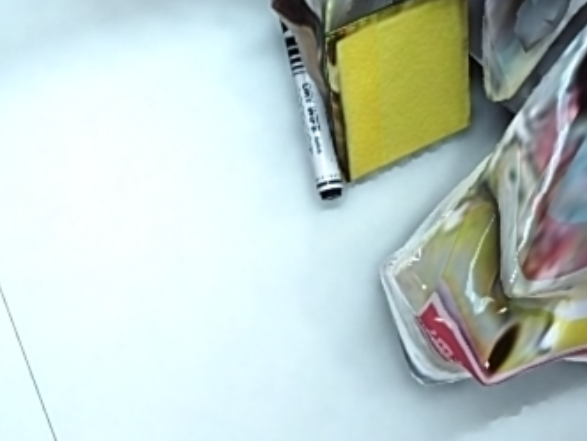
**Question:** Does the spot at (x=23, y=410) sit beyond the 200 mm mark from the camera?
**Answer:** Yes

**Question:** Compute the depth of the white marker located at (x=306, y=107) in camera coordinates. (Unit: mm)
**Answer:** Around 547 mm

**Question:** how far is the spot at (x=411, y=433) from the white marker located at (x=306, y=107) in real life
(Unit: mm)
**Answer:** Around 204 mm

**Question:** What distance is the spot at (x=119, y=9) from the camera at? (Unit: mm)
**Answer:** Around 551 mm

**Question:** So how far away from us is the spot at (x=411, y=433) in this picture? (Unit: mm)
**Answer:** Around 526 mm

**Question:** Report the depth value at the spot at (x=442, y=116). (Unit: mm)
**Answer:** Around 559 mm

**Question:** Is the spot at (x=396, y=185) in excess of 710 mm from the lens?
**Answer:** No

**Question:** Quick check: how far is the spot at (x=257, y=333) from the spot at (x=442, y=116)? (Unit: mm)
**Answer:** Around 177 mm

